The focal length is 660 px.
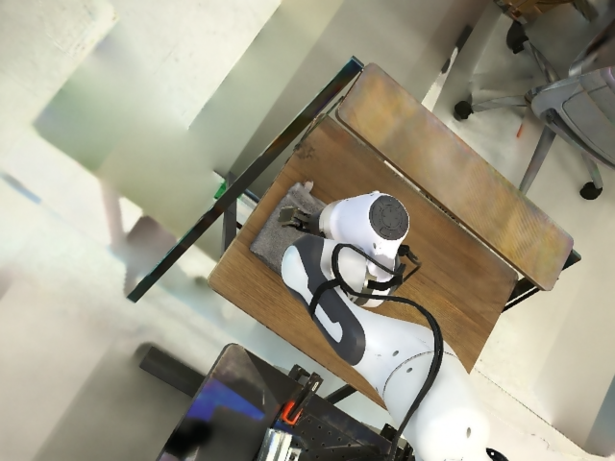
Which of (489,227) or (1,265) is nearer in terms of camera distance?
(489,227)

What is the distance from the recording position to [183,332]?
6.507 ft

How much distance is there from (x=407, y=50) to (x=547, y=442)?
59.96 inches

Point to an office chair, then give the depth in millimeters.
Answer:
(586, 128), 2004 millimeters

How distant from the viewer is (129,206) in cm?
195.3

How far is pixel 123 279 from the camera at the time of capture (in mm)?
1931

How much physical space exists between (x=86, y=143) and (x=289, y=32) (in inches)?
29.81

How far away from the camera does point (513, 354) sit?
2429 millimetres

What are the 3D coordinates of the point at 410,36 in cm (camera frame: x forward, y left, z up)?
(237.1, -36.9, 69.5)

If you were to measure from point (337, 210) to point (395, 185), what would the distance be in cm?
42.3

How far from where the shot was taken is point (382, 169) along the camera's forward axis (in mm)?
1474

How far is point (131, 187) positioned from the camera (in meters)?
1.960

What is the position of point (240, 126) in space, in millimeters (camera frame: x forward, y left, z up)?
(2103, 212, 330)

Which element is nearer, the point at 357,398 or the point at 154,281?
the point at 154,281

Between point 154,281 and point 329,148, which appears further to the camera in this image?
point 154,281

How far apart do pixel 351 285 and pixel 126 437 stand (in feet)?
3.880

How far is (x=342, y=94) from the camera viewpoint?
2.249m

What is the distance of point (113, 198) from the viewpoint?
1939 millimetres
